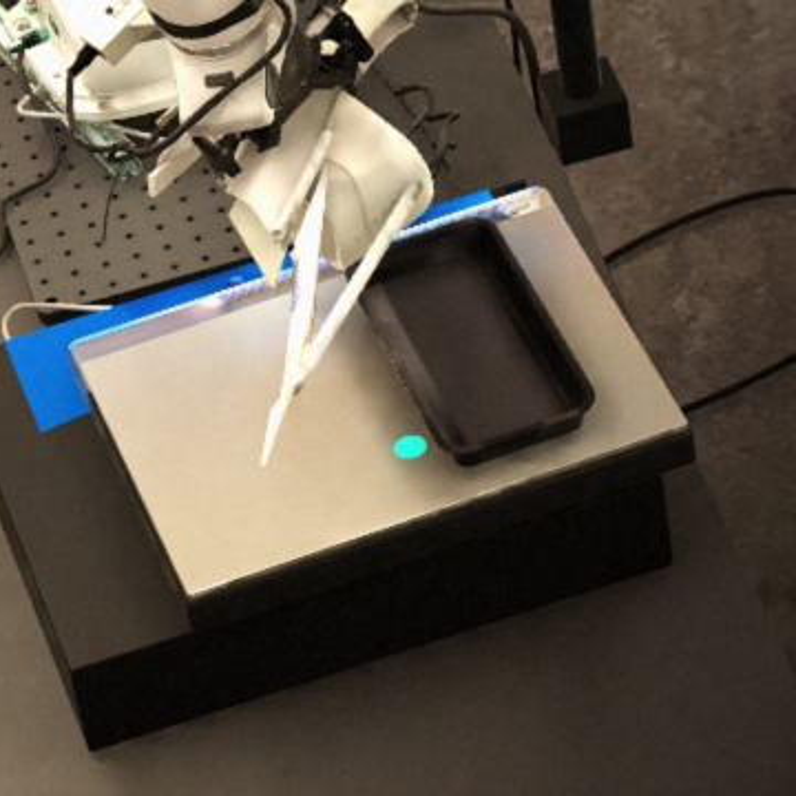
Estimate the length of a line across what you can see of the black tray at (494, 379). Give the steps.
Physical span: about 12.3 cm
Edge pixels: (402, 381), (543, 303)
Apparent span = sqrt((543 - 402)^2 + (381 - 303)^2) = 161 px
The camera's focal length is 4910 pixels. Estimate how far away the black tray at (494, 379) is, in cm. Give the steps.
Depth = focal length * physical span / apparent span = 4910 * 12.3 / 161 = 375.1 cm
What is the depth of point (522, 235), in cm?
366.8
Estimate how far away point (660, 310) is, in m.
4.891
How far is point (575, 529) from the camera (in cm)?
351.9
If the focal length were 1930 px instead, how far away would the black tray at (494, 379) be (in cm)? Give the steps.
Depth = focal length * physical span / apparent span = 1930 * 12.3 / 161 = 147.4 cm
